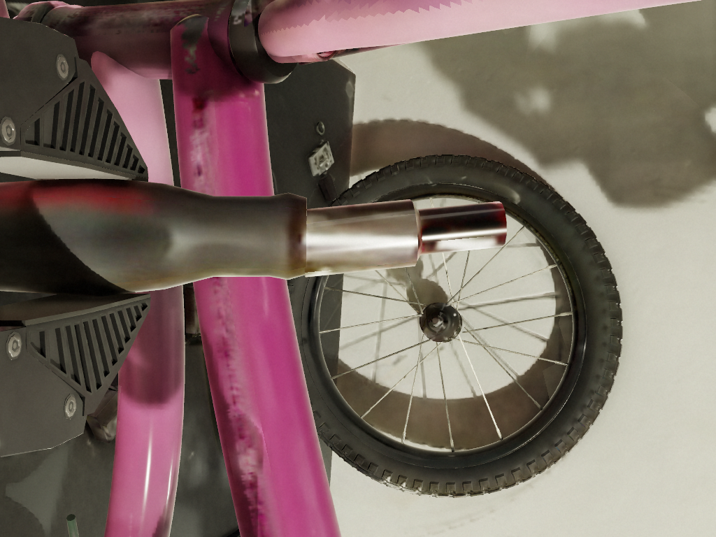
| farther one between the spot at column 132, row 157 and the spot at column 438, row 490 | the spot at column 438, row 490 |
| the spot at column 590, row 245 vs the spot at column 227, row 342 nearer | the spot at column 227, row 342 |
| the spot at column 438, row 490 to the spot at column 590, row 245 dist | 32 centimetres |
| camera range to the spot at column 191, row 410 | 72 centimetres |
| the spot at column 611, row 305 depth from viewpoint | 76 centimetres |
